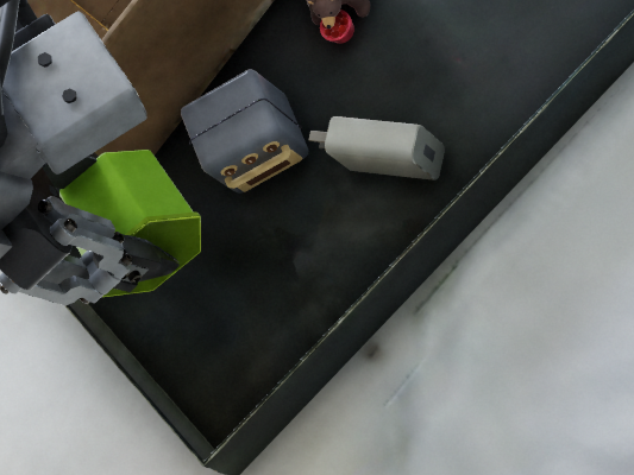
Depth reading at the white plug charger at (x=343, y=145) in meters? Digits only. 1.024
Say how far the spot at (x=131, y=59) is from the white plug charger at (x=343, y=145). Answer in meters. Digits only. 0.108
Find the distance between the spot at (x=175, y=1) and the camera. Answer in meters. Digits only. 1.038
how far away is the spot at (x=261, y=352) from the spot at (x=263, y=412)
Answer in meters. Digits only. 0.046
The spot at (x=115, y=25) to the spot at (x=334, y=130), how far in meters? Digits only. 0.112
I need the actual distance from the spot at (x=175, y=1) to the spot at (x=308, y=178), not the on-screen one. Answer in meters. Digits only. 0.107
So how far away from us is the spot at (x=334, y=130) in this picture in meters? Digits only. 1.027
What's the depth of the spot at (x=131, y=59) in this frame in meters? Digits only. 1.040
